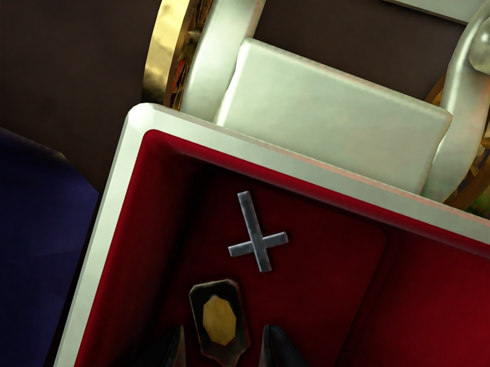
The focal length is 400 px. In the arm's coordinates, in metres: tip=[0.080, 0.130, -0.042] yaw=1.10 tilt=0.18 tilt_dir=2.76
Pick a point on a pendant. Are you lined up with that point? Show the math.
Pendant: pixel (225, 319)
Where the gripper would land: (222, 340)
Error right in the image ~ 0.001 m
Error up in the image ~ 0.006 m
Image right, in the arm's axes = (cos(yaw), sin(yaw)) = (cos(1.10), sin(1.10)) = (0.454, 0.891)
Image up, in the arm's axes = (-sin(yaw), cos(yaw)) = (-0.891, 0.454)
Move = error right * image right + error up * image up = 0.001 * (0.454, 0.891) + 0.006 * (-0.891, 0.454) = (-0.005, 0.004) m
New position = tip + move = (0.080, 0.130) + (-0.005, 0.004) = (0.075, 0.134) m
Distance to move = sqrt((-0.005)**2 + 0.004**2) = 0.006 m
Lined up (within 0.02 m)? 0.006 < 0.02, so yes
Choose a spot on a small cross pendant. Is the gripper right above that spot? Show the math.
Small cross pendant: pixel (255, 239)
Where the gripper would land: (222, 340)
Error right in the image ~ 0.008 m
Error up in the image ~ 0.026 m
Image right, in the arm's axes = (cos(yaw), sin(yaw)) = (cos(1.10), sin(1.10)) = (0.454, 0.891)
Image up, in the arm's axes = (-sin(yaw), cos(yaw)) = (-0.891, 0.454)
Move = error right * image right + error up * image up = 0.008 * (0.454, 0.891) + 0.026 * (-0.891, 0.454) = (-0.020, 0.019) m
New position = tip + move = (0.080, 0.130) + (-0.020, 0.019) = (0.060, 0.149) m
Distance to move = sqrt((-0.020)**2 + 0.019**2) = 0.028 m
Lined up (within 0.02 m)? 0.028 >= 0.02, so no
